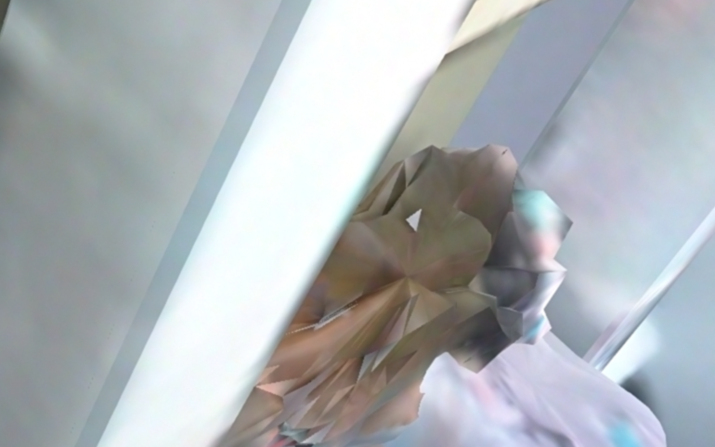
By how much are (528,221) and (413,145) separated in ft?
0.154

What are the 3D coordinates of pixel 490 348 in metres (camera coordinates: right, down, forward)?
(0.029, 0.027, 0.363)

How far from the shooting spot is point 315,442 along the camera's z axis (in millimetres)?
328

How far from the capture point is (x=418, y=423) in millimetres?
346

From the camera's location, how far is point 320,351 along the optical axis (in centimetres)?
33.1

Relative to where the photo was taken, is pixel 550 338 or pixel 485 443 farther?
pixel 550 338

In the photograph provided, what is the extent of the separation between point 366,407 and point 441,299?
0.030 metres

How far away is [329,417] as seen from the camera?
12.61 inches

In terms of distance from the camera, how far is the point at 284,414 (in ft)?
1.064

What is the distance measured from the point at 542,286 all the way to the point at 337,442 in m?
0.078

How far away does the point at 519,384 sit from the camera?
0.378 m

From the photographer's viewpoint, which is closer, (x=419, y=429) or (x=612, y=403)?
(x=419, y=429)

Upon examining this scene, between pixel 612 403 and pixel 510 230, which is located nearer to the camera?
pixel 510 230

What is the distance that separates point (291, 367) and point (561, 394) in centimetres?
9.8

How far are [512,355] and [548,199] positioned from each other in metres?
0.038

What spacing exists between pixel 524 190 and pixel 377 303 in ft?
0.243

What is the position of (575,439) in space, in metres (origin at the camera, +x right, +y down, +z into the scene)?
(0.049, 0.049, 0.376)

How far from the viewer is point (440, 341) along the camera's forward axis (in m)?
0.349

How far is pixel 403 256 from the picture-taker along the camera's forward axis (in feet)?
1.117

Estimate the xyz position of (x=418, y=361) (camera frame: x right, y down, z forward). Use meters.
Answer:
(0.013, 0.028, 0.343)

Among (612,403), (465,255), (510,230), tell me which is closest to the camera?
(465,255)

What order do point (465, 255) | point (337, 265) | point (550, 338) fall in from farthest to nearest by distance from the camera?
point (550, 338) > point (465, 255) > point (337, 265)

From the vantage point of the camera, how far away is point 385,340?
1.113 ft
